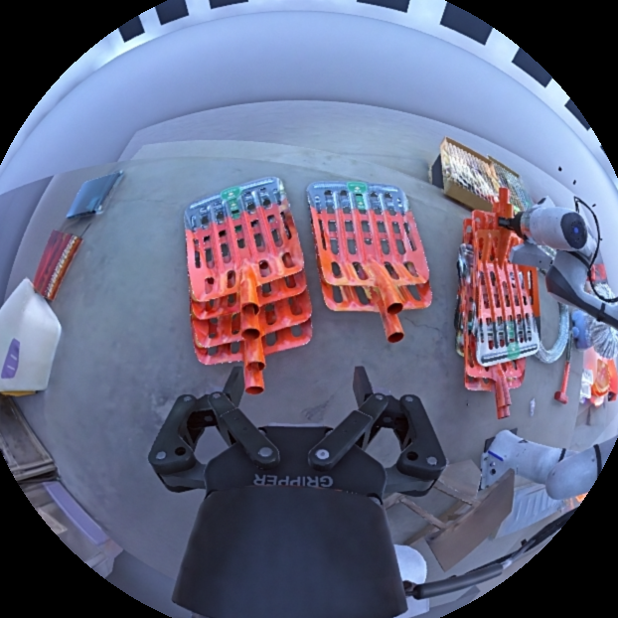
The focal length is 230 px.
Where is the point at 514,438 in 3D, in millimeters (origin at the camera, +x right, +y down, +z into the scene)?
(650, 409, 448)

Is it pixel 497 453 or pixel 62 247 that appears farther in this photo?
pixel 62 247

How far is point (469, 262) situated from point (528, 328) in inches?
12.35

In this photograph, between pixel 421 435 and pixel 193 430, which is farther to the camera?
pixel 193 430

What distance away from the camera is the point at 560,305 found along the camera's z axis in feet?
1.987

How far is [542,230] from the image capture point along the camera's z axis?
27.3 cm

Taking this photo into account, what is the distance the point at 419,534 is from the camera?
432mm

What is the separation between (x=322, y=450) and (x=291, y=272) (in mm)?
468

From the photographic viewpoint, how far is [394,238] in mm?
632

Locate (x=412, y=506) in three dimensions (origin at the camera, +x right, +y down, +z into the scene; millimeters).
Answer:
(264, 498, 396)

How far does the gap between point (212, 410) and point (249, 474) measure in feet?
0.184

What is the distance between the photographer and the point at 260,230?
2.045 ft

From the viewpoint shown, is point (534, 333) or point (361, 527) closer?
point (361, 527)

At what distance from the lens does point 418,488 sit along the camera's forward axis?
0.079m

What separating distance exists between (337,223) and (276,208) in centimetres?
18.3

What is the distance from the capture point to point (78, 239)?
622 mm

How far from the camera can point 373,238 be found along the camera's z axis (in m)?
0.629
